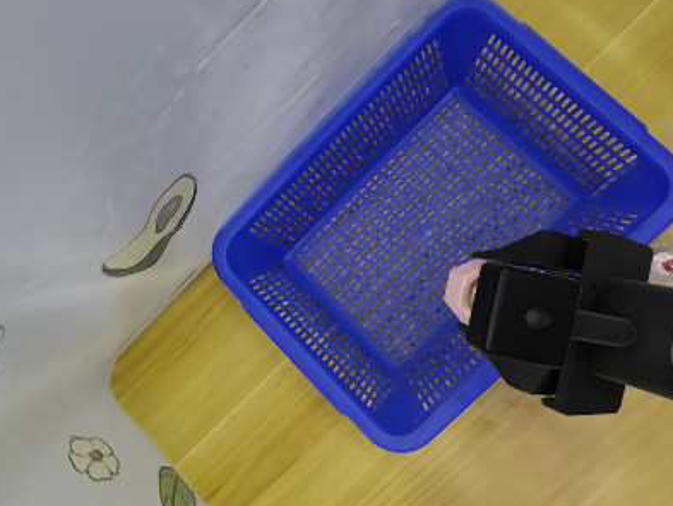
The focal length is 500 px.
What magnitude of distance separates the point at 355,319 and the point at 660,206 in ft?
0.949

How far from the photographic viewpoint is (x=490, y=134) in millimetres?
514

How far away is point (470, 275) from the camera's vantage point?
1.142 ft

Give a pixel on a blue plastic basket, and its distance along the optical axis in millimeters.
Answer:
(398, 414), 457 millimeters

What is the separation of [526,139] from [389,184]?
0.140 metres

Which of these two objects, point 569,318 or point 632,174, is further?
point 632,174

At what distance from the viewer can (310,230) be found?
537 mm

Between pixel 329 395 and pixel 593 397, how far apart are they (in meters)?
0.216

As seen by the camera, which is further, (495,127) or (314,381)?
(495,127)

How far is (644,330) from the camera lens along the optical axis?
25.3cm

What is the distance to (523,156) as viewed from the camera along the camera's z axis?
20.05 inches

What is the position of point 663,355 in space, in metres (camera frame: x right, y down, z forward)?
(0.156, 0.049, 0.245)

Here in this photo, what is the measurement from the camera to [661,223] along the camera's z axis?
0.402 m

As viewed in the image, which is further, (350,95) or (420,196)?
(420,196)

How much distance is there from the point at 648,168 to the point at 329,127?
264 mm

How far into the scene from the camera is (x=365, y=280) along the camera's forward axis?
532 millimetres

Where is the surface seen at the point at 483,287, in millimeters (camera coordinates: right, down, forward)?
(69, 16, 238)

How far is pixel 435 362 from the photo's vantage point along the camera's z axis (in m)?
0.480
